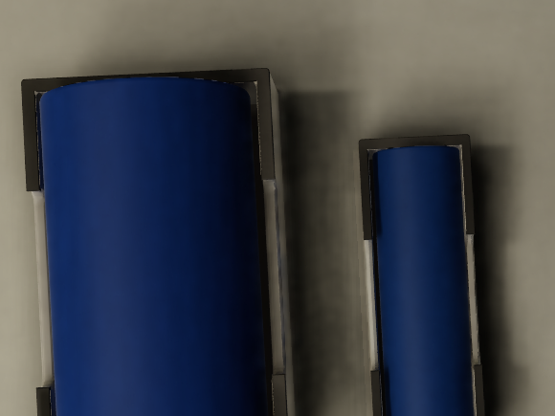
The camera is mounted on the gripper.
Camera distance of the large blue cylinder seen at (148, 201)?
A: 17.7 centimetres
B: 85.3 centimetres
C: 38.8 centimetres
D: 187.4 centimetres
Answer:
A
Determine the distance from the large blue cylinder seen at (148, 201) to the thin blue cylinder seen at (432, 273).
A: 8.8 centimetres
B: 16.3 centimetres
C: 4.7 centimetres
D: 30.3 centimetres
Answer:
C
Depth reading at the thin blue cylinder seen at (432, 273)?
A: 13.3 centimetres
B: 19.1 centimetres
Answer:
B
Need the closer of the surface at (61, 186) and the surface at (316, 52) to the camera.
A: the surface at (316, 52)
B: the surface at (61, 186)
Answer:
B
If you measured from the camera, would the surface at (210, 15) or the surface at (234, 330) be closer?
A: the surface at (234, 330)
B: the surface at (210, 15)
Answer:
A
